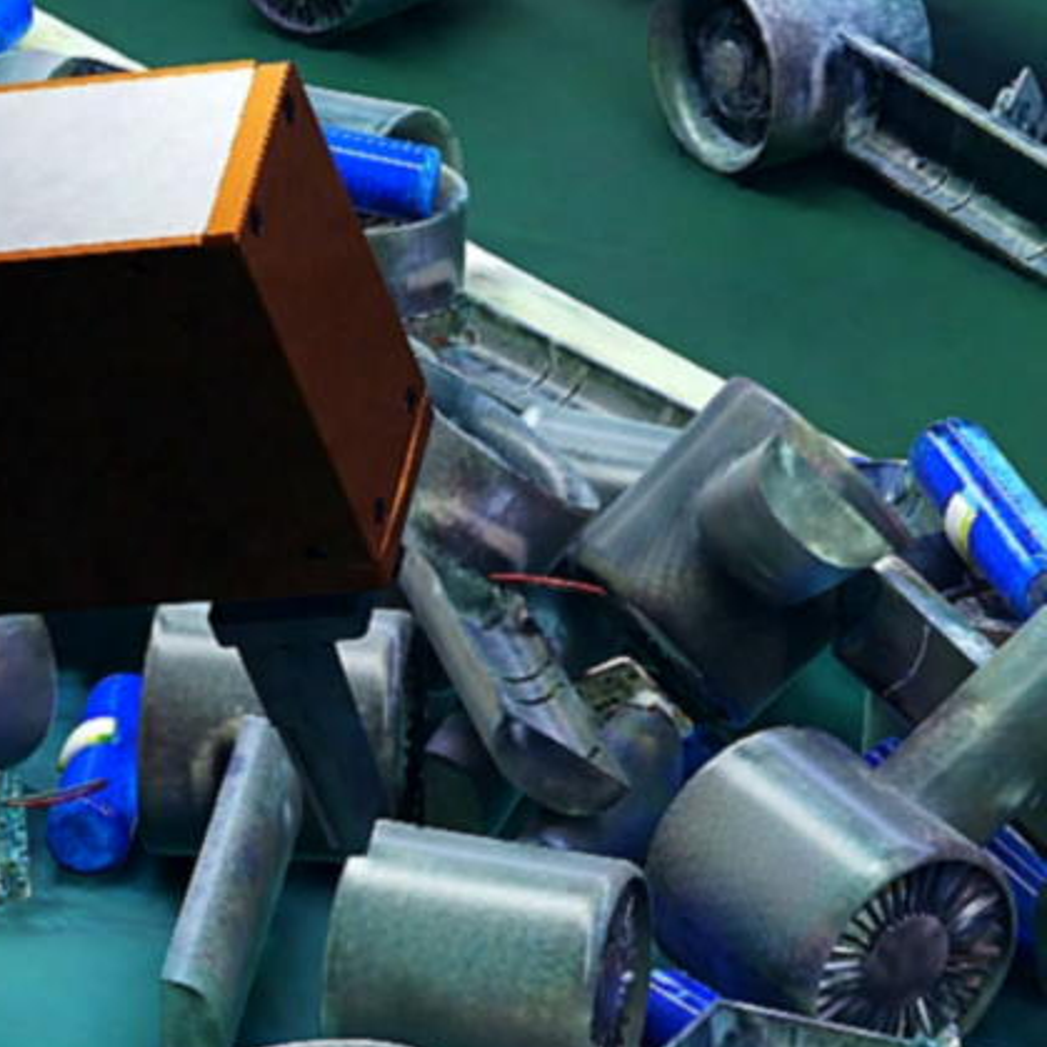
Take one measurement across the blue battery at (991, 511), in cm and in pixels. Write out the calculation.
True size: about 1.9 cm
Opposite edges: (952, 543), (1026, 485)
Size in the image = sqrt((1026 - 952)^2 + (543 - 485)^2) = 94 px
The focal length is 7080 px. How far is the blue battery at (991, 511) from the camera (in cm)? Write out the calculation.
Depth = focal length * true size / size in the image = 7080 * 1.9 / 94 = 143.1 cm
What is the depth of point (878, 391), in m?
1.66
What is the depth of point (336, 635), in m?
1.21
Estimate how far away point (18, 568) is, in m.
1.21
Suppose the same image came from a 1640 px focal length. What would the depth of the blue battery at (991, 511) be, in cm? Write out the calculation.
Depth = focal length * true size / size in the image = 1640 * 1.9 / 94 = 33.1 cm
